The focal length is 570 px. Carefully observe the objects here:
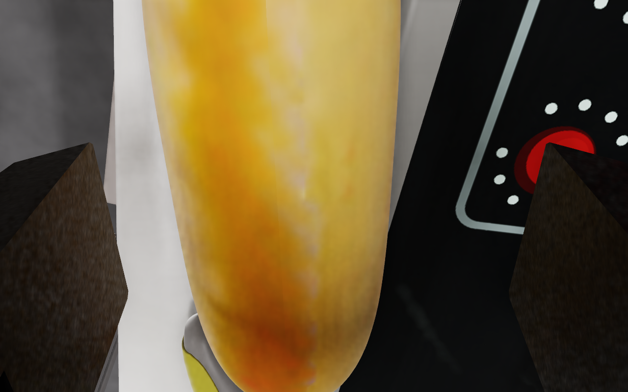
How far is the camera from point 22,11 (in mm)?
603

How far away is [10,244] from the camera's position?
0.05 metres

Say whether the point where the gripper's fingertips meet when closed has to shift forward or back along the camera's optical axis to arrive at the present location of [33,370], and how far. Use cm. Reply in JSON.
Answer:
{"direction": "back", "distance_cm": 2.1}

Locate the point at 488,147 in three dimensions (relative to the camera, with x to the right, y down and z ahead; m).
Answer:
(0.033, -0.009, 0.108)

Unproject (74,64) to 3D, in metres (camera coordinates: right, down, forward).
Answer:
(-0.268, -0.147, 0.636)

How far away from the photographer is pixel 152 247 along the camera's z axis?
123mm

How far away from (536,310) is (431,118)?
43 mm

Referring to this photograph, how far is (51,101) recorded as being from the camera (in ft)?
2.16

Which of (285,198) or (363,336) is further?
(363,336)

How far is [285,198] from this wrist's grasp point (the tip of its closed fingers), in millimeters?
6

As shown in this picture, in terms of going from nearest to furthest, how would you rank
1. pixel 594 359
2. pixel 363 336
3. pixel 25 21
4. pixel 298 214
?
pixel 594 359
pixel 298 214
pixel 363 336
pixel 25 21

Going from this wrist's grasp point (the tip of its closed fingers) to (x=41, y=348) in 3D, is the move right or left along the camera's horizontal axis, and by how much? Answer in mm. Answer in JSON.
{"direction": "left", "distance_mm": 28}

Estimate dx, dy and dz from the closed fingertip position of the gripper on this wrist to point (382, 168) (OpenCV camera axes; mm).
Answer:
(9, -8, 7)

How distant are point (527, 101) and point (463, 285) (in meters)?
0.04

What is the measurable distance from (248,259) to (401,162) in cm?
4.1

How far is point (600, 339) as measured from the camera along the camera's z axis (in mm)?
56

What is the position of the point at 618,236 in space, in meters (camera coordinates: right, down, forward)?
(0.028, 0.004, 0.053)

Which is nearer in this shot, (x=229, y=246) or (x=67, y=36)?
(x=229, y=246)

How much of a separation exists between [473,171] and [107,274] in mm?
70

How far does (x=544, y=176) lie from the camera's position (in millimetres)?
70

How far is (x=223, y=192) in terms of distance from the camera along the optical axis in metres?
0.08

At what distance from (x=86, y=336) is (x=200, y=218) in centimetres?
2.3

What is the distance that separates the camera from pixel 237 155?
0.07 m

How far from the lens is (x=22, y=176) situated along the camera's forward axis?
2.40 inches

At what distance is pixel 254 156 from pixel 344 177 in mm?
13

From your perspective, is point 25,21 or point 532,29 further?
point 25,21

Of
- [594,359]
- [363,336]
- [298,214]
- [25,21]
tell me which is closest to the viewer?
[594,359]
